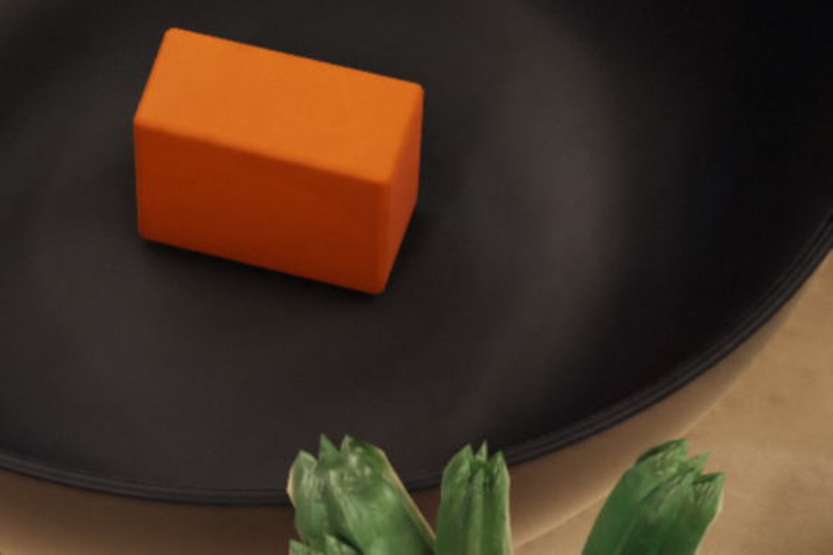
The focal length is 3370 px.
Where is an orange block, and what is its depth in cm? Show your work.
Position in the image: (290, 162)
Opposite edges: (133, 128), (416, 194)
Apparent size = √((416 − 133)² + (194 − 128)²) = 291 px
Actual size ≈ 4.3 cm
Depth = focal length × actual size ÷ apparent size = 3370 × 4.3 ÷ 291 = 49.8 cm
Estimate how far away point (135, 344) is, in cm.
47.4
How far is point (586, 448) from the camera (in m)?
0.394
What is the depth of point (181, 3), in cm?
51.1
